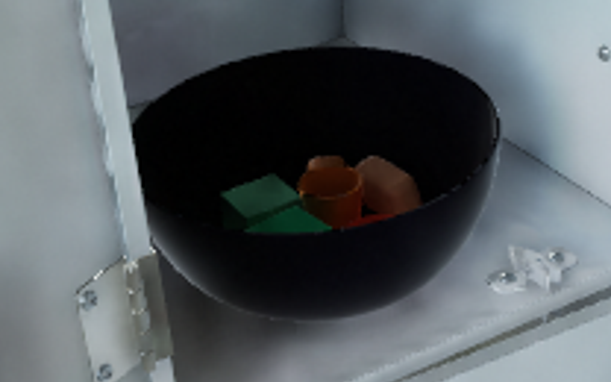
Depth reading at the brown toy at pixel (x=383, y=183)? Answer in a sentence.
From the viewpoint of this photo, the brown toy at pixel (x=383, y=183) is 0.604 m away.
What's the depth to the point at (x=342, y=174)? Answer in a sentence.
Looking through the camera, the point at (x=342, y=174) is about 0.621 m away.
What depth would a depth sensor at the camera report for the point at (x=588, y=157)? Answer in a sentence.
The camera sees the point at (x=588, y=157) at a depth of 0.622 m.
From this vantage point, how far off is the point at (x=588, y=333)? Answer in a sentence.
From where the picture was taken, the point at (x=588, y=333) is about 0.562 m away.
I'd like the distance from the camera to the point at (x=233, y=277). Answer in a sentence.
The distance between the lens and the point at (x=233, y=277) is 0.527 m.
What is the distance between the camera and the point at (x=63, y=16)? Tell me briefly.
The point at (x=63, y=16) is at a depth of 0.396 m.
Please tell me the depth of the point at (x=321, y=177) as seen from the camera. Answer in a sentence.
The distance between the camera and the point at (x=321, y=177) comes out to 0.622 m.
